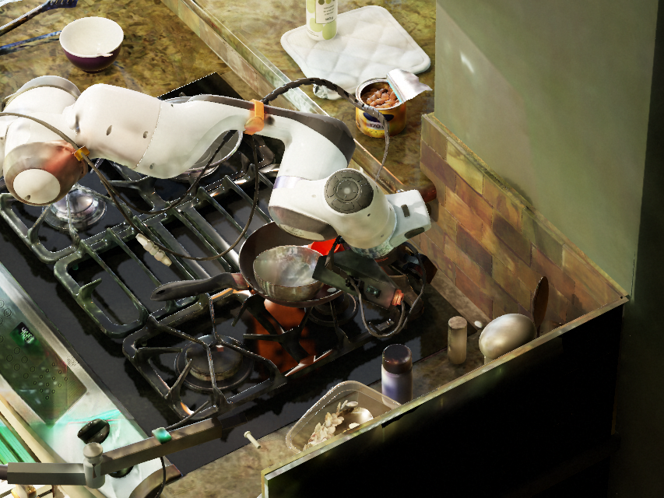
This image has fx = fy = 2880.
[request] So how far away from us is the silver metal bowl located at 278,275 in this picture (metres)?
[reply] 4.63
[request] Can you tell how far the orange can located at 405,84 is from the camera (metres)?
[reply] 4.71
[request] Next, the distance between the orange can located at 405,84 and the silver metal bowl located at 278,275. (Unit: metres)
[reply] 0.38
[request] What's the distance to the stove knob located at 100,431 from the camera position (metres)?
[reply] 4.49
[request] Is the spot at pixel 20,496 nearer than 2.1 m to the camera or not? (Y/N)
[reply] N.
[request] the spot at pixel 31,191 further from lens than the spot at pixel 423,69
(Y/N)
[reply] N.
